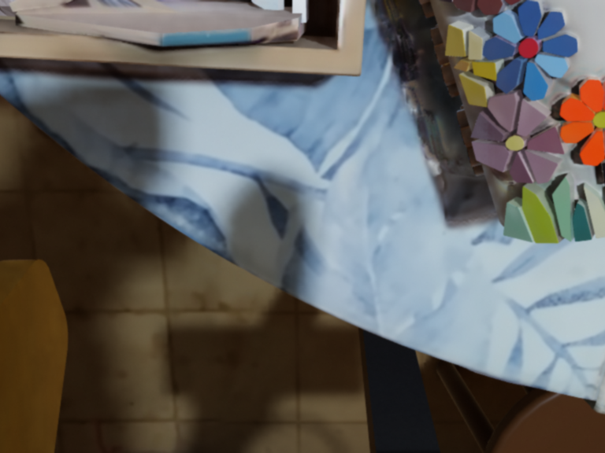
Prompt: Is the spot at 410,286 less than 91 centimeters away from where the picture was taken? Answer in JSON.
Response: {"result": true}

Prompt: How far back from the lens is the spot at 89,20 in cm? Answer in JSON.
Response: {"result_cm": 31.0}

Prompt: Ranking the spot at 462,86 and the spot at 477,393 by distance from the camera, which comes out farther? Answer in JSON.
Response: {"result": "spot at 477,393"}

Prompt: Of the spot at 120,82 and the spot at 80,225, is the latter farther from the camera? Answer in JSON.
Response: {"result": true}

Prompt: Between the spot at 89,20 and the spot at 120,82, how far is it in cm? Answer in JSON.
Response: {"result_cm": 7.8}

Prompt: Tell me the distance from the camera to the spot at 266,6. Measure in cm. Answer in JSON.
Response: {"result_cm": 34.5}

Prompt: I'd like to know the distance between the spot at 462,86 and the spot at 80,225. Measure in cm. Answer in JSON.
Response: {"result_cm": 101.7}

